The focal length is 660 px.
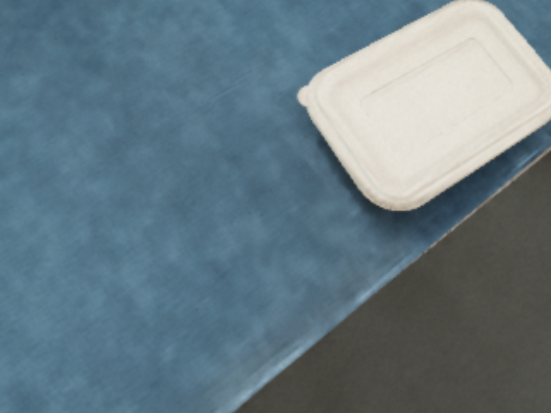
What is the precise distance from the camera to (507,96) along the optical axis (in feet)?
1.576

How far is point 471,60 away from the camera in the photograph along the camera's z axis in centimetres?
49.4

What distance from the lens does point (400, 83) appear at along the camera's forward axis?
49.1 cm

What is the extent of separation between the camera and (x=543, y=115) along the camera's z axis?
47.3 cm
